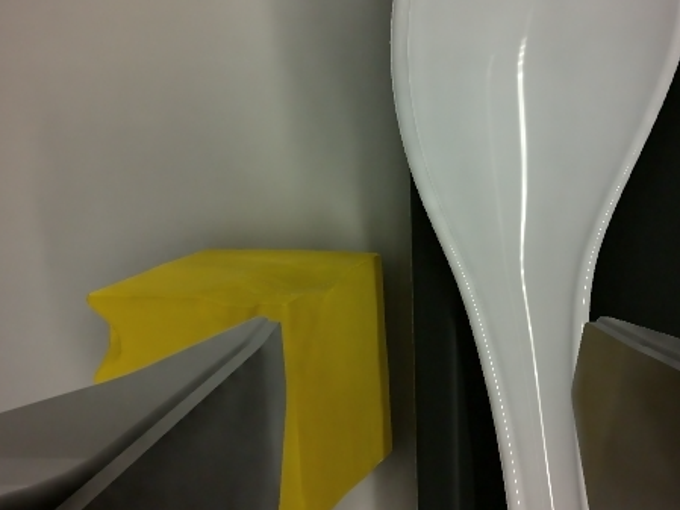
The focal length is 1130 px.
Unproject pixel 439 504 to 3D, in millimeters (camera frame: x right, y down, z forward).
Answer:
(15, 38, 171)

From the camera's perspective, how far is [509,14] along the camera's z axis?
0.154 metres

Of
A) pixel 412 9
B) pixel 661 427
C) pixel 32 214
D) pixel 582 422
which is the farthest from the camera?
pixel 32 214

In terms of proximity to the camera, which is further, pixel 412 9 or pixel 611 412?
pixel 412 9

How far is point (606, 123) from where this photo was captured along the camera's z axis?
0.157m

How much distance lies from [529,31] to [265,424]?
0.274 ft

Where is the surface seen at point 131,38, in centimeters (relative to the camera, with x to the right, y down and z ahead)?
(-3.6, -3.7, 19.5)

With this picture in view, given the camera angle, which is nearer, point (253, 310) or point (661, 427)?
point (661, 427)

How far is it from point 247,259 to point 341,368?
2.6 cm

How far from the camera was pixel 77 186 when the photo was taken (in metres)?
0.205

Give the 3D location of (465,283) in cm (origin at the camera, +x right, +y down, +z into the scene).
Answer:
(1.7, 0.4, 15.6)

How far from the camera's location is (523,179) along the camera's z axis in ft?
0.532

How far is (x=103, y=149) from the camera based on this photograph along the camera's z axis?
0.202m

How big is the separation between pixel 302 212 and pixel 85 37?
0.167 ft

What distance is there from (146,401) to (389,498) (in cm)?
13.4

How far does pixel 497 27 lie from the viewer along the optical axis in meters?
0.155

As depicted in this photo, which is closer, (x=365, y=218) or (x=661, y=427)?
(x=661, y=427)

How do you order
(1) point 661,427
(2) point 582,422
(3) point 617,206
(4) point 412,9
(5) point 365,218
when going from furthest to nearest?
(5) point 365,218
(3) point 617,206
(4) point 412,9
(2) point 582,422
(1) point 661,427

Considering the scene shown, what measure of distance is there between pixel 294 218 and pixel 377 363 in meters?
0.028

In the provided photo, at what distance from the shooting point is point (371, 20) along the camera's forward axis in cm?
17.6

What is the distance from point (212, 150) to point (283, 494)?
63 millimetres

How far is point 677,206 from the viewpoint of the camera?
159mm

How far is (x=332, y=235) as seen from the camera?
186 mm
